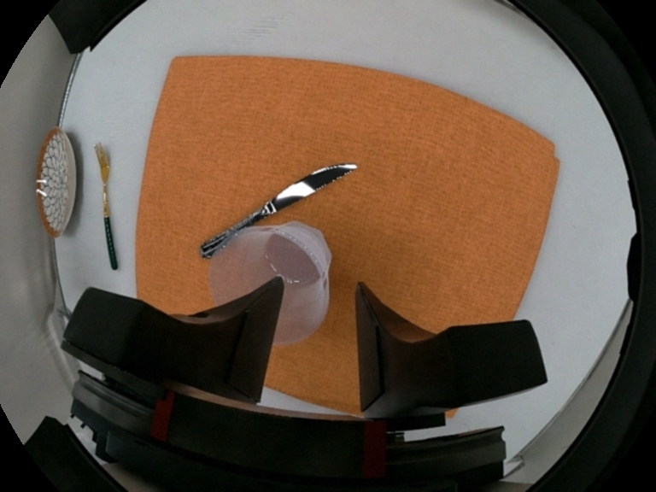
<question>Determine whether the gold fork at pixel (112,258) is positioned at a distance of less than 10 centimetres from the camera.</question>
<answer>no</answer>
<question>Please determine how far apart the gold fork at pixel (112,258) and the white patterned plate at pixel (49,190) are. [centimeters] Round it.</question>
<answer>about 28 centimetres</answer>
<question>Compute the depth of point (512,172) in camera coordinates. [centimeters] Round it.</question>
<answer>about 19 centimetres</answer>
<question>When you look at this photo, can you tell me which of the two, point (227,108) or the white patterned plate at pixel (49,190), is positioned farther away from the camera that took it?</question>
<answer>the white patterned plate at pixel (49,190)</answer>
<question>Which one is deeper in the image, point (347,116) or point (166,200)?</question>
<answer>point (166,200)</answer>
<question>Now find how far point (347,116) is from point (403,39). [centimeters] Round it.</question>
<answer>about 11 centimetres</answer>
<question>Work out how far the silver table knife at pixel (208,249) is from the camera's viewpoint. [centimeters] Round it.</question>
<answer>about 25 centimetres</answer>
